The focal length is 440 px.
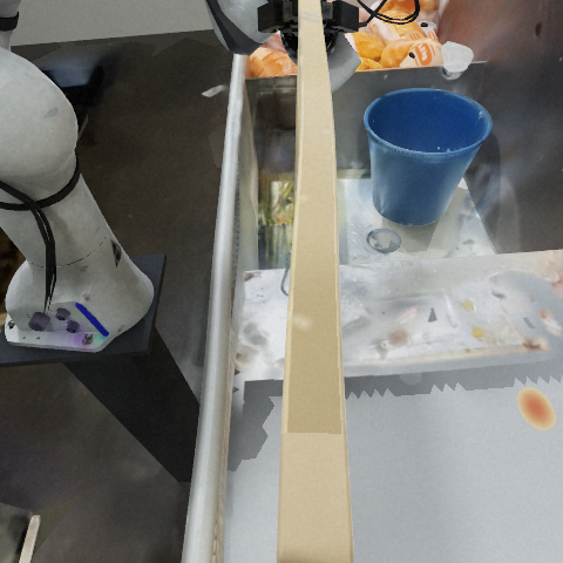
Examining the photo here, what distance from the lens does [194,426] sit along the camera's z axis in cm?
106.6

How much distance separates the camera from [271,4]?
0.562 m

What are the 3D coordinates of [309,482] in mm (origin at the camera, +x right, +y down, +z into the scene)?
(8, 57, 122)

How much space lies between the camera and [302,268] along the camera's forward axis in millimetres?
181

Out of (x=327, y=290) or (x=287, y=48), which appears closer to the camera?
(x=327, y=290)

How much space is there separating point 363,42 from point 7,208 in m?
1.152

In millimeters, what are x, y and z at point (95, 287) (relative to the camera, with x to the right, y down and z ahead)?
(-251, 11, 624)

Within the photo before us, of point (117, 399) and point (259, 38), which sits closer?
point (259, 38)

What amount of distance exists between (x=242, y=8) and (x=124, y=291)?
1.557ft

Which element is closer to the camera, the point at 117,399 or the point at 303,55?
the point at 303,55

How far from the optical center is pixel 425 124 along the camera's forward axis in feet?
3.854

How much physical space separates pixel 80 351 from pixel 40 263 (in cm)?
15.2

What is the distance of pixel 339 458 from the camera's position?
0.127m

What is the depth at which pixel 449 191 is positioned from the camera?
1071mm

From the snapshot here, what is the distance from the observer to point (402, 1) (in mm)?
1412

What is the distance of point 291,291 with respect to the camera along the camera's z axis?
0.568 feet

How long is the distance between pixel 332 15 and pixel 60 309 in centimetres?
51.8
